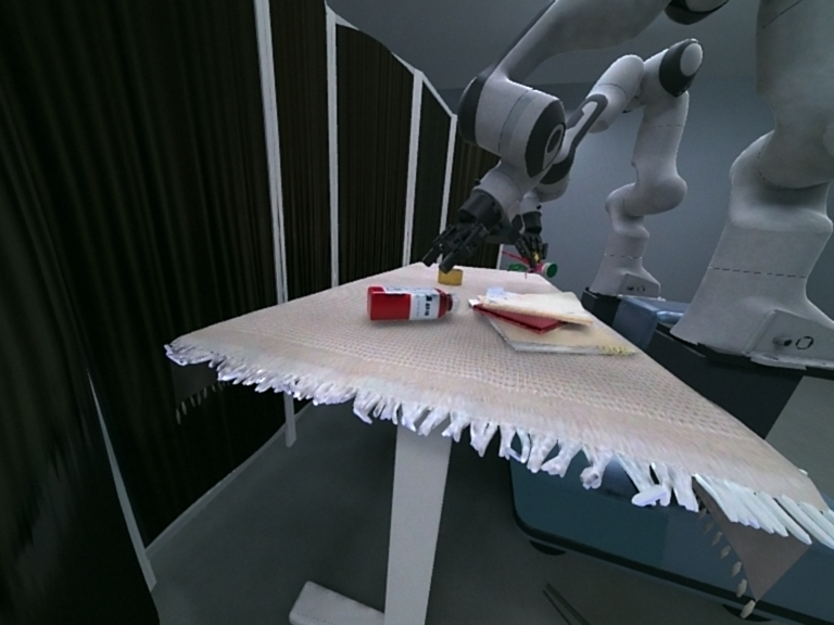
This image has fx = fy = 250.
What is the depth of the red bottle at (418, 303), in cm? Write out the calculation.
Physical span ~ 17.5 cm
Opposite edges: (367, 303), (452, 303)
Span in the image = 452 - 367 = 85 px
Distance from the camera = focal length * physical span / span in the image = 250 * 17.5 / 85 = 51.5 cm
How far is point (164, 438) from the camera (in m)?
0.61
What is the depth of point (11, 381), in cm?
24.2
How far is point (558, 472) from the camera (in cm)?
20.5
